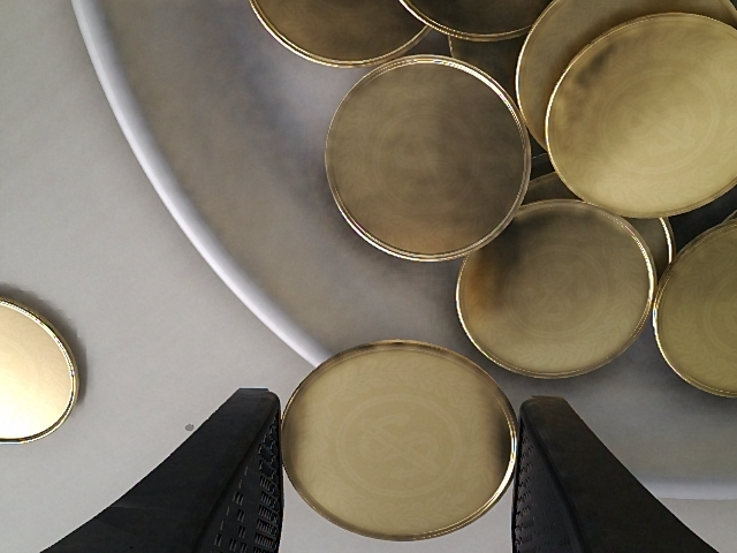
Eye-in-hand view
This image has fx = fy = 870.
(1) Please tell me the depth of the gold coin at (x=416, y=467) as seen from the camera.
Solution: 4.8 inches
(2) Please tell me the depth of pixel (x=19, y=24) as seen from the camera.
Solution: 5.6 inches
(3) Please tell me the depth of pixel (x=576, y=266) as seen from the camera.
Solution: 5.7 inches
(4) Please tell me the depth of pixel (x=355, y=379) as seen from the camera.
Solution: 4.6 inches
(5) Please tell me the depth of pixel (x=169, y=542) as seen from the camera.
Solution: 3.1 inches
(6) Please tell me the depth of pixel (x=75, y=57) as seen from the camera.
Solution: 5.7 inches
